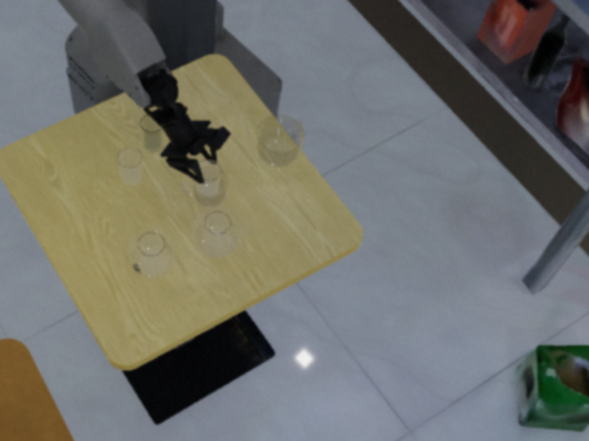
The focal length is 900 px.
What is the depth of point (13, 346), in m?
2.12
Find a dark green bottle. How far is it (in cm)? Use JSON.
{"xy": [547, 43], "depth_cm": 222.4}
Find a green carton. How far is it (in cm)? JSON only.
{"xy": [565, 383], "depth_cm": 241.2}
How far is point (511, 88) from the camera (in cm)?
236.0
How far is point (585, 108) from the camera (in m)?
2.19
